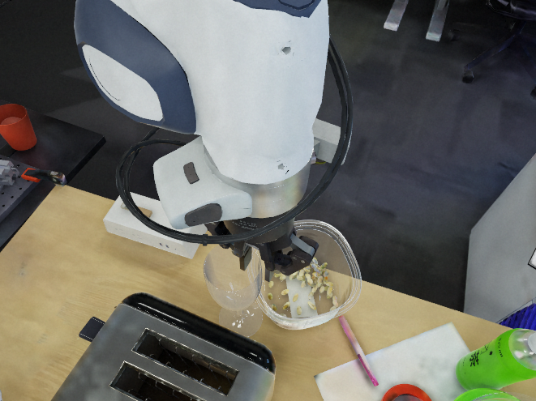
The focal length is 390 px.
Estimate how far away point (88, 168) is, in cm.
183.4
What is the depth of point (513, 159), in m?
1.933
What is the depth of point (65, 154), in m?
0.911
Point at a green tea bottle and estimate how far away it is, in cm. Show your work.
Location: (520, 344)
Opposite edges: (501, 333), (516, 382)
Apparent size = sqrt((516 - 501)^2 + (382 - 333)^2) = 51 px
True size ≈ 7.0 cm
Distance = focal length * true size / apparent size = 390 * 7.0 / 51 = 53.5 cm
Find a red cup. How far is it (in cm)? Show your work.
Location: (17, 132)
Opposite edges: (2, 136), (28, 115)
Apparent size = sqrt((28 - 2)^2 + (136 - 115)^2) = 33 px
True size ≈ 7.4 cm
Distance = focal length * true size / apparent size = 390 * 7.4 / 33 = 87.5 cm
